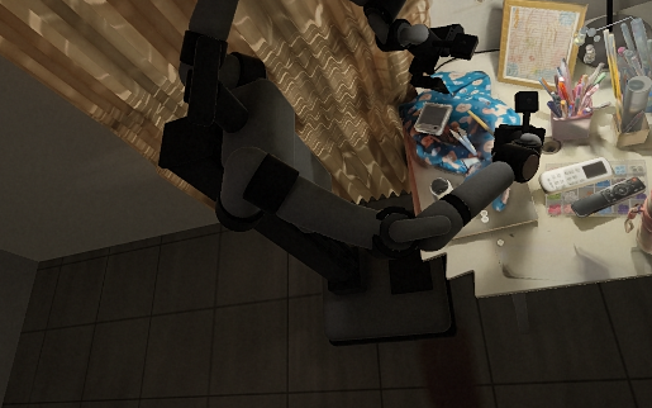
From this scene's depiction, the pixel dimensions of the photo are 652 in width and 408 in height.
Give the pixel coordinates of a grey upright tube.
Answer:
(639,100)

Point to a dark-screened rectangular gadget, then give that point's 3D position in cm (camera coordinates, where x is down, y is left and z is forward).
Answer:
(431, 121), at (-22.3, -28.1, 124.7)

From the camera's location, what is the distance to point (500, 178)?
0.830 meters

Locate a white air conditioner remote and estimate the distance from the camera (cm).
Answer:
(576, 175), 105.8 cm

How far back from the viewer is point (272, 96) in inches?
35.04

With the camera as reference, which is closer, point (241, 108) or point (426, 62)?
point (241, 108)

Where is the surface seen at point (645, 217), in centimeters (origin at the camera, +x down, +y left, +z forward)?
(2.4, -58.1, 87.4)

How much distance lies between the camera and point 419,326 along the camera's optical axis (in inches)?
63.44

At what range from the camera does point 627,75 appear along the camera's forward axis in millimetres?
1040

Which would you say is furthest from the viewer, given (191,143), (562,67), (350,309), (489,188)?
(350,309)

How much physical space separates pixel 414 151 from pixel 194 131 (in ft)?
2.042

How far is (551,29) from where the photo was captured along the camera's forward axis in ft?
3.606

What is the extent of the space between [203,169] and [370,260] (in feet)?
3.213

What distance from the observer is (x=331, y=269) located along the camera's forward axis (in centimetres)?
156.0

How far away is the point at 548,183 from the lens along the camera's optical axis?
3.524 feet

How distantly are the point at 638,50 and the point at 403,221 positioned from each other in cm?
67.9

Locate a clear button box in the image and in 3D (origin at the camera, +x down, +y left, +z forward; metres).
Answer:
(557, 207), at (0.007, -0.522, 1.070)

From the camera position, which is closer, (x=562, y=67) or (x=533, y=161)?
(x=533, y=161)

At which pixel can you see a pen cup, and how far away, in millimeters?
(622, 137), 1057 millimeters

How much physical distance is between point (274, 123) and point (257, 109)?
4.2 cm

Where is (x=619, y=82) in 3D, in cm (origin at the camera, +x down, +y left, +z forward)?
(-26.0, -62.9, 102.6)

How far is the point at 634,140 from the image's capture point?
1.067 meters
